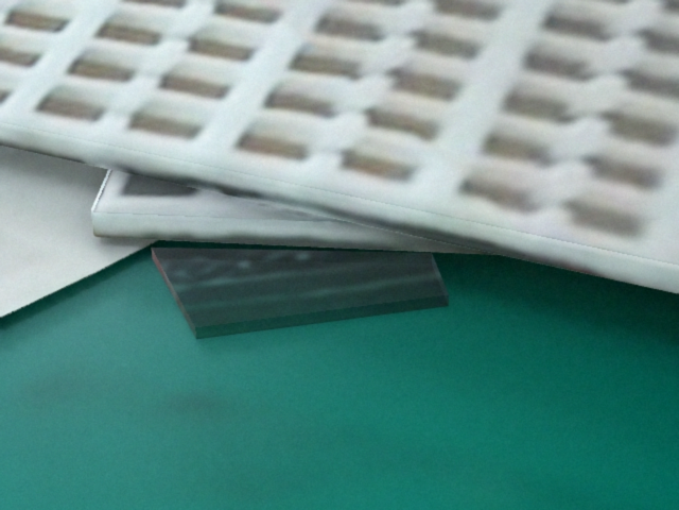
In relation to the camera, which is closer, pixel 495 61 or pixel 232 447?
pixel 232 447

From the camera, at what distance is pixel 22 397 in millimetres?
481

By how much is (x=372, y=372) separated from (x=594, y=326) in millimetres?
80

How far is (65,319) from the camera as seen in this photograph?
20.29 inches

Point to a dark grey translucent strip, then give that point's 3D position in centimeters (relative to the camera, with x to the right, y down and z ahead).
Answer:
(357, 283), at (0.6, 1.0, 52.1)

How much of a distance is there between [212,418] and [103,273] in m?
0.092

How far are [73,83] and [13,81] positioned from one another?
26 mm

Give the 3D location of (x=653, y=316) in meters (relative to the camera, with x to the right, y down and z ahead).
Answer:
(0.109, 0.021, 0.513)

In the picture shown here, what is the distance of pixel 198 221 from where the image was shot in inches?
20.80

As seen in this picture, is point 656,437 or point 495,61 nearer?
point 656,437

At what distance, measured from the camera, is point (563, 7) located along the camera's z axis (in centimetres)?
56.6

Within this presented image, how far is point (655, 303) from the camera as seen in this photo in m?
0.519

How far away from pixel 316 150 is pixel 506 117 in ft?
0.225

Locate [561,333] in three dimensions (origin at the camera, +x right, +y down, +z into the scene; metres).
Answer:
(0.076, 0.027, 0.505)

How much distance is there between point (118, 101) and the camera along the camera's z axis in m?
0.564

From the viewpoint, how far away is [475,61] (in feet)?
1.805

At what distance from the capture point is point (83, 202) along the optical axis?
0.567 meters

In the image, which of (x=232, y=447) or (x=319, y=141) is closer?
(x=232, y=447)
